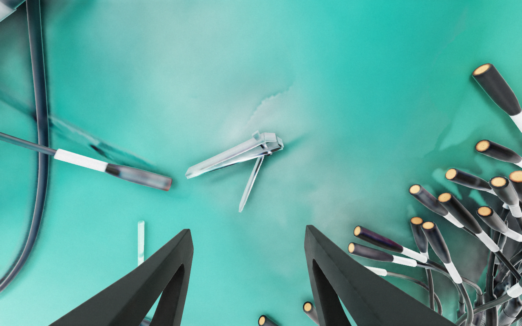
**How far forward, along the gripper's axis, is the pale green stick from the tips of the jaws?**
3.6 cm

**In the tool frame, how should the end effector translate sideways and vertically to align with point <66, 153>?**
Left: 8.6 cm, up: 3.6 cm

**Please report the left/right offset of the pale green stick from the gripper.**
Left: 7.6 cm

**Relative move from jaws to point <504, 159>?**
Right: 15.2 cm, up: 2.2 cm, forward: 3.4 cm

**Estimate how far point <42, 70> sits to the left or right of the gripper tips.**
Left: 9.5 cm

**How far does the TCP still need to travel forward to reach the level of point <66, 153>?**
2.1 cm

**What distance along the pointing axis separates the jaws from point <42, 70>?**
3.7 cm

